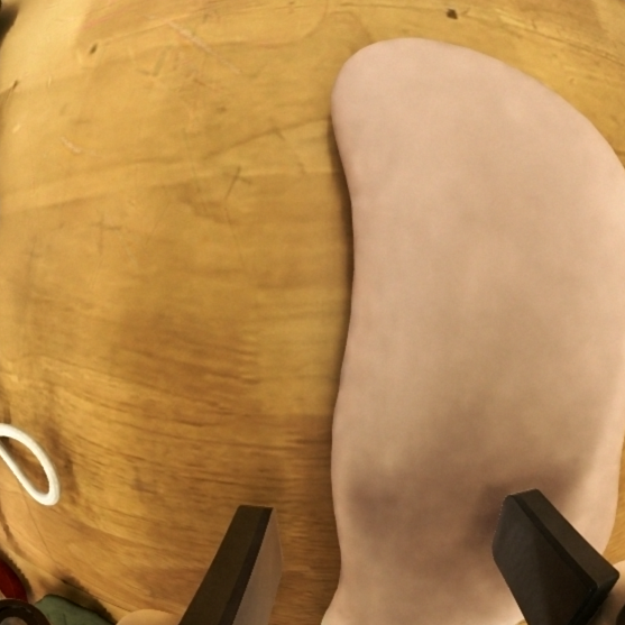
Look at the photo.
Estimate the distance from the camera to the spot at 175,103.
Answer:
approx. 10 centimetres
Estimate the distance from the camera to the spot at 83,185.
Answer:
approx. 11 centimetres
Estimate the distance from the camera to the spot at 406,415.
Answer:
approx. 7 centimetres
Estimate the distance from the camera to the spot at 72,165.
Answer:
approx. 11 centimetres
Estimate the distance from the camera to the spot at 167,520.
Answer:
approx. 12 centimetres
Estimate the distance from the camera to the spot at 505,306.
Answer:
approx. 7 centimetres
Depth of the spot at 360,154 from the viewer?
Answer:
approx. 7 centimetres
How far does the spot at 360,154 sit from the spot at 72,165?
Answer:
approx. 12 centimetres
